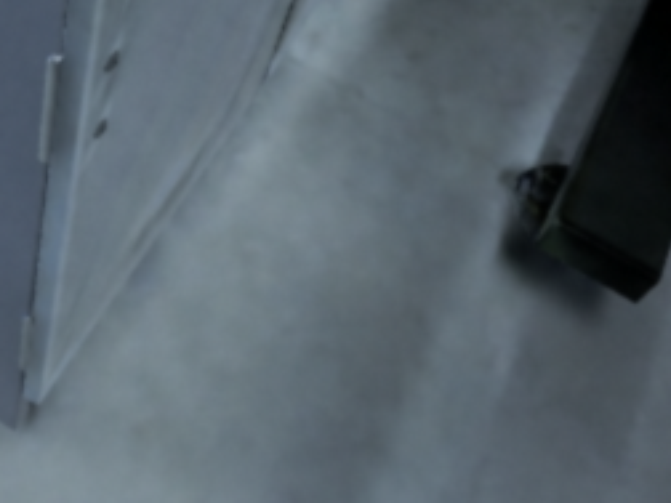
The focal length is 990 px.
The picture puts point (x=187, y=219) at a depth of 62 centimetres.
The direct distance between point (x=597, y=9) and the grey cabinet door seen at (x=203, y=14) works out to 56 centimetres.
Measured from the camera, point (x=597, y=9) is 86 centimetres away.
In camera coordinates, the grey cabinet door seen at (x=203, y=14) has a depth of 38 centimetres.
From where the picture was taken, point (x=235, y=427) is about 56 centimetres away.
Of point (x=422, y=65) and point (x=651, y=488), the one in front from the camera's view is point (x=651, y=488).
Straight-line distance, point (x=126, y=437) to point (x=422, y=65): 37 centimetres.
